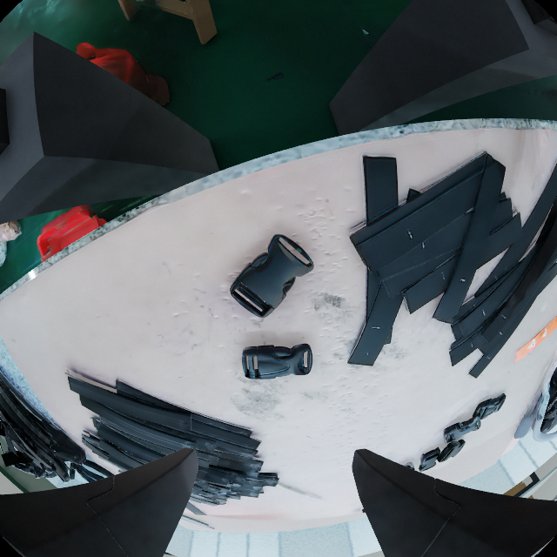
The real-world distance between the black strap at (132, 445) and the long webbing strap at (464, 327) is approximately 0.319 metres.
Between point (189, 412) and point (335, 487), the one more in the foreground is point (189, 412).
Along the camera's viewing axis, the black plastic buckle at (272, 278) is 0.141 metres out.
Point (535, 358) and the black plastic buckle at (272, 278) sit about 0.334 metres from each other.
The photo places the long webbing strap at (464, 327) at a depth of 0.165 metres.
The distance from point (93, 134) to point (352, 392) is 0.331 metres.
